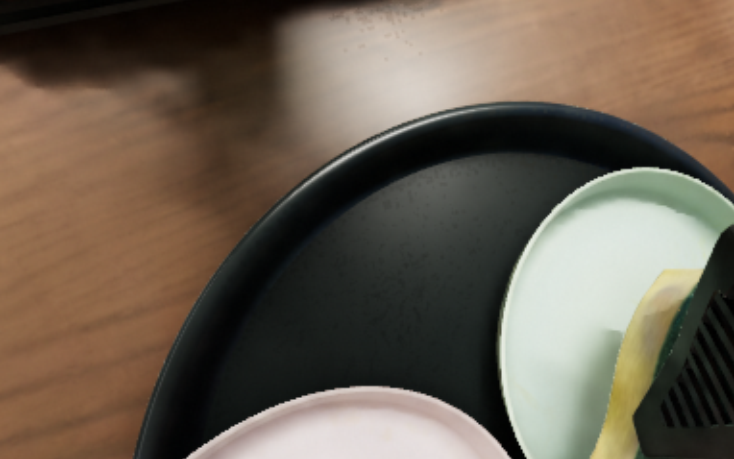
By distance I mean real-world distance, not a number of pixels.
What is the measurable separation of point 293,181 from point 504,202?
0.10m

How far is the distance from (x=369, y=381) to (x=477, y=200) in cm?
10.2

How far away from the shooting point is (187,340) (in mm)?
156

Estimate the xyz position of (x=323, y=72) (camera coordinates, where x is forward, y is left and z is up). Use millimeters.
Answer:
(207, 17, 71)

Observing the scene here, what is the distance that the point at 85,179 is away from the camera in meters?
0.18

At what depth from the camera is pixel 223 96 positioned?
198 mm

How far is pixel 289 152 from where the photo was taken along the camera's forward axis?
0.651 feet

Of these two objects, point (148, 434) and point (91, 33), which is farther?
point (91, 33)

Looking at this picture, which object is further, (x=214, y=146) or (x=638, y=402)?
(x=214, y=146)

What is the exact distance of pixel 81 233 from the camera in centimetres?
18.1

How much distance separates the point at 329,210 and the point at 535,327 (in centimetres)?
11.6

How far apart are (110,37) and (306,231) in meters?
0.11

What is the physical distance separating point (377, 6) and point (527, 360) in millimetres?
189

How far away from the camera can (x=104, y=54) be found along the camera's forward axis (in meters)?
0.19

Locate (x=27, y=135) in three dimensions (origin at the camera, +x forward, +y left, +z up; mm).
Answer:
(183, 126, 34)

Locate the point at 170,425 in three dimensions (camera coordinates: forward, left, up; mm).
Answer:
(155, 69, -72)

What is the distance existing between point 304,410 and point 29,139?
0.15 metres

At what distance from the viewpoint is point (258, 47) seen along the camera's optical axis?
0.667 feet

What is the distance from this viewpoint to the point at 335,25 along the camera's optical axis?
0.21 meters

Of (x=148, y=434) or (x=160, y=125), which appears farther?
(x=160, y=125)

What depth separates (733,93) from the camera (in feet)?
0.82
